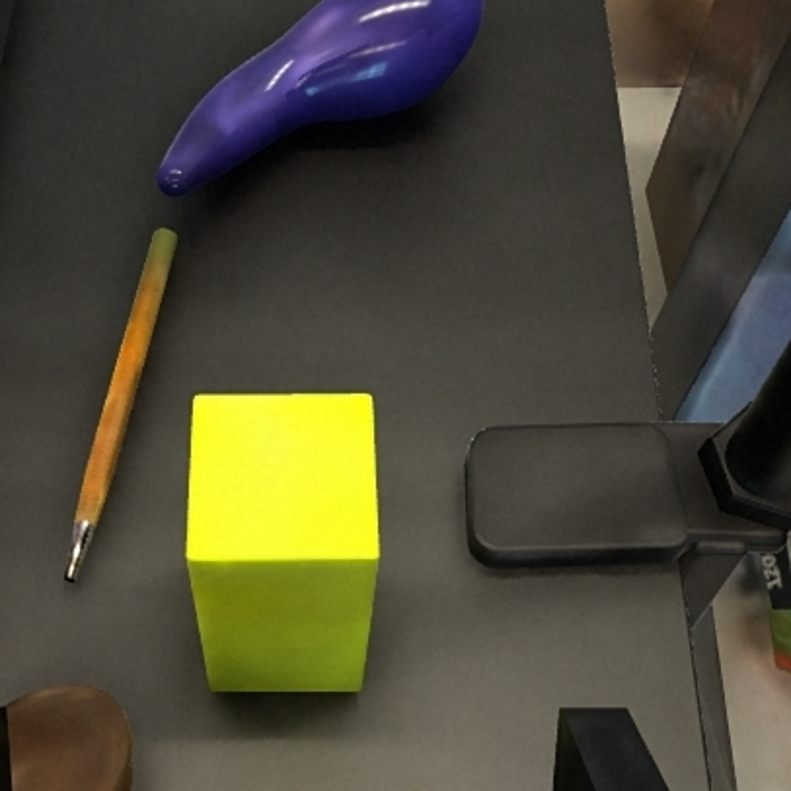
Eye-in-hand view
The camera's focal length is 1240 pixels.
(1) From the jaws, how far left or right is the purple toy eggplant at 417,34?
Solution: 3 centimetres right
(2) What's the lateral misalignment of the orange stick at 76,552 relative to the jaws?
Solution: 4 centimetres left
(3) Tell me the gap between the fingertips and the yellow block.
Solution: 5 centimetres
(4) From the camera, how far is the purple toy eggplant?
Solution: 29 centimetres
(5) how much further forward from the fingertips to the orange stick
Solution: 11 centimetres
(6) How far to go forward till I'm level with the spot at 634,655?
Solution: 9 centimetres
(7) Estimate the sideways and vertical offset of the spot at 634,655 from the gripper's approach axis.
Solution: 7 centimetres right, 4 centimetres down
